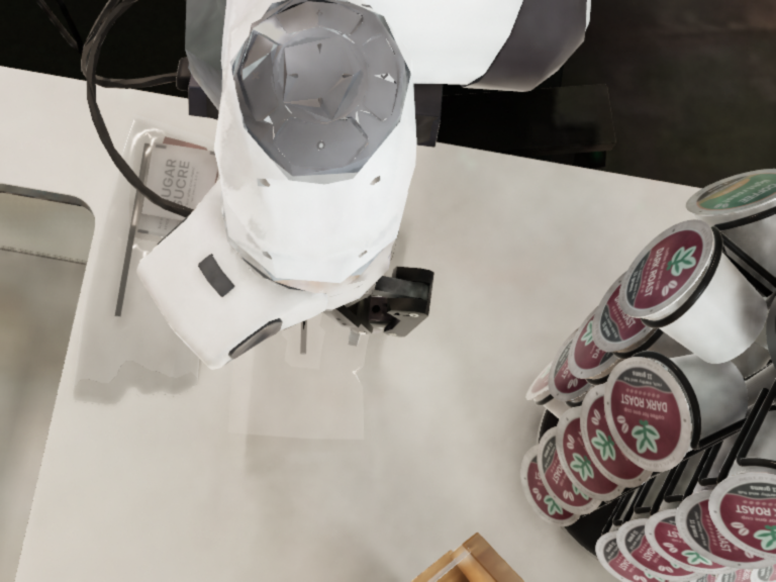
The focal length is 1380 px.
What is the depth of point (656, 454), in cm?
59.2
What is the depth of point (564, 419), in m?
0.71
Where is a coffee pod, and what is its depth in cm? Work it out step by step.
Pixel: (635, 406)
Edges: (622, 360), (674, 465)
Span in pixels = sqrt((674 - 622)**2 + (465 - 360)**2) = 117 px
Physical span ~ 5.0 cm
Depth = focal length * physical span / span in pixels = 1380 * 5.0 / 117 = 59.0 cm
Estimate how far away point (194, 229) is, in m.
0.66
